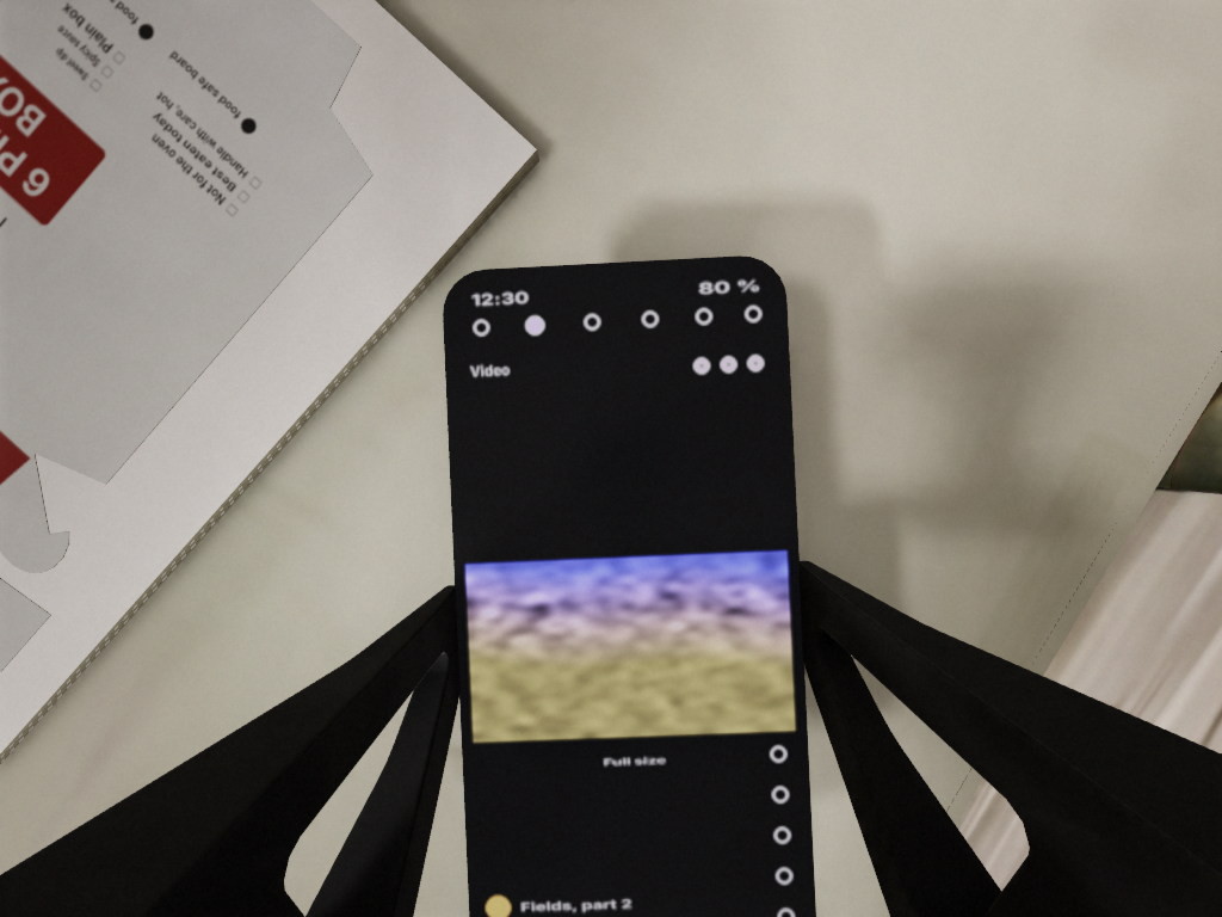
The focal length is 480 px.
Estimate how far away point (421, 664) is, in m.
0.089
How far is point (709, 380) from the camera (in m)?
0.107
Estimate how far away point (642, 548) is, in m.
0.107
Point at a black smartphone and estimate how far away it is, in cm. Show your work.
Position in the image: (604, 426)
Endpoints: (456, 600), (799, 585)
Size in pixels = sqrt((799 - 456)**2 + (600 - 585)**2) = 343 px
Actual size ~ 7.7 cm
Depth = focal length * actual size / size in pixels = 480 * 7.7 / 343 = 10.8 cm
